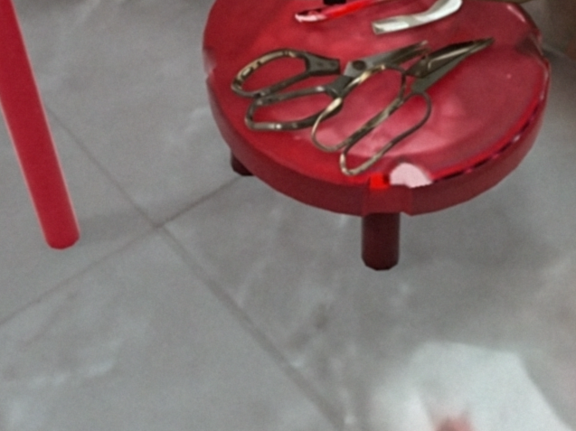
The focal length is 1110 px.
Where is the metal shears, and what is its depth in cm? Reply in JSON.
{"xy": [422, 72], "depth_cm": 105.8}
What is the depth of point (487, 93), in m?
1.058
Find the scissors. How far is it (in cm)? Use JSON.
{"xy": [324, 67], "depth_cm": 107.0}
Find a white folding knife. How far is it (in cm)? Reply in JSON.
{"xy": [446, 4], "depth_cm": 113.4}
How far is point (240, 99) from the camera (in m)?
1.047
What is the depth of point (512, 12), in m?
1.135
